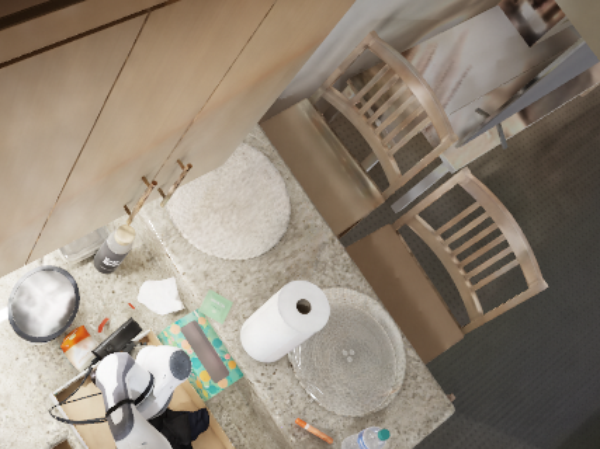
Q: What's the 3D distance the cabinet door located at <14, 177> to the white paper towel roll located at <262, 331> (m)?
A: Roughly 1.15 metres in a straight line.
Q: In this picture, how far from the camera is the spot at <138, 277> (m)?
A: 2.73 metres or so.
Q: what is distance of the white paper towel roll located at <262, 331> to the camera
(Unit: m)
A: I'd estimate 2.52 metres.
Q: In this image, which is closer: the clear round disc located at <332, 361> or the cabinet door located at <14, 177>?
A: Should be the cabinet door.
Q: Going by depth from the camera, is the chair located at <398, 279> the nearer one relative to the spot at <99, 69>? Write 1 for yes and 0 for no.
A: 0
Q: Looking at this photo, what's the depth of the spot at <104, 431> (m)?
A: Close to 2.52 metres.
